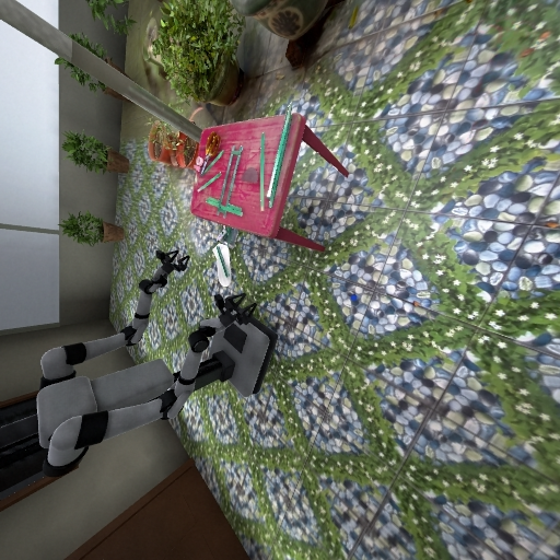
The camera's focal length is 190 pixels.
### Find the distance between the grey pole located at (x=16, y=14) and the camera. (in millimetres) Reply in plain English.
That's 716 mm.

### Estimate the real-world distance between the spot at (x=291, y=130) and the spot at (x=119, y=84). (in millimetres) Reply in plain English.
Around 1018 mm, point to point.

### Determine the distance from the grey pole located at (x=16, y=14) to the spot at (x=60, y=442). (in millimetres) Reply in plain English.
Somewhere around 1506 mm.

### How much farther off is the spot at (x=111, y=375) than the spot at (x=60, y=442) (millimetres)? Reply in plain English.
Depth difference is 302 mm.

